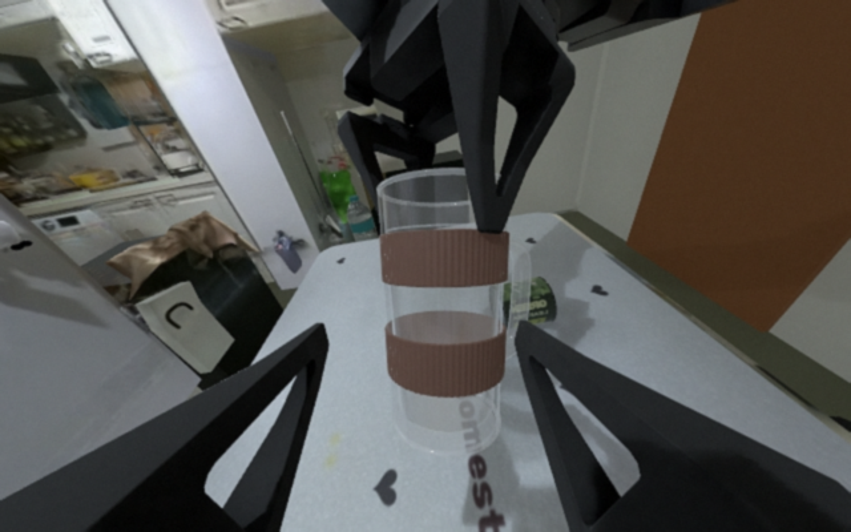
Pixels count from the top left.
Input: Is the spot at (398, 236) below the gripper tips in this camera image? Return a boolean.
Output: False.
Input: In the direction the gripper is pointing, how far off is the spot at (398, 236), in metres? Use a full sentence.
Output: The approach-axis offset between the TCP and the spot at (398, 236) is 0.022 metres.
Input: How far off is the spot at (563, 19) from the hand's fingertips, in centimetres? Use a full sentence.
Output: From the fingertips, the distance to the spot at (563, 19) comes to 32.1 centimetres.
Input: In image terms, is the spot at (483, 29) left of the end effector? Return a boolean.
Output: False
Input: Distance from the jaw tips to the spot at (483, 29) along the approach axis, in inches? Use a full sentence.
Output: The forward distance from the fingertips along the gripper's axis to the spot at (483, 29) is 0.7 inches.
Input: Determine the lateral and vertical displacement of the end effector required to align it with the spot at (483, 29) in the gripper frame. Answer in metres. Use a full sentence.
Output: To center the spot at (483, 29) on the tool axis, the gripper moves 0.019 metres right and 0.105 metres up.
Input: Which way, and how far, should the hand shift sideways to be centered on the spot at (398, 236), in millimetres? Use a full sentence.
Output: In the left-right direction, the spot at (398, 236) is displaced from the claw by 10 millimetres left.
